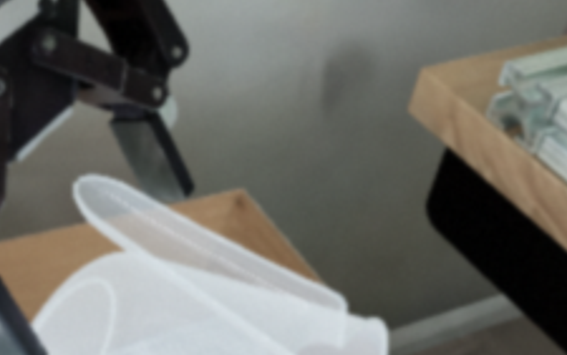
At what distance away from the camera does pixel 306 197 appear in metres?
1.180

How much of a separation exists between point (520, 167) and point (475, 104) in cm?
4.8

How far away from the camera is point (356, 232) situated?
1.273 metres

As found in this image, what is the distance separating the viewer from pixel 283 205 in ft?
3.827

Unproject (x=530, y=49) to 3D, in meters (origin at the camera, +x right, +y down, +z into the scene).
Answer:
(0.151, -0.079, 0.685)

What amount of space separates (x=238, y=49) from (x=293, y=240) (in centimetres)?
29.5

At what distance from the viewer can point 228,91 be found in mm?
1017

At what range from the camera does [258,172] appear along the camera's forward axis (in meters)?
1.111

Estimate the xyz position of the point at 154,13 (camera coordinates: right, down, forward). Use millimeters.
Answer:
(-47, -59, 401)

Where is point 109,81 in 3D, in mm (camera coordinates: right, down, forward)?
(-59, -33, 377)

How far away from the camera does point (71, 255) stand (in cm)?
59.5

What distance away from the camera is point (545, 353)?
1547mm

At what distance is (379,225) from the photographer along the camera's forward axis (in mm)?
1288

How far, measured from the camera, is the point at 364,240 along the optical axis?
4.235 feet
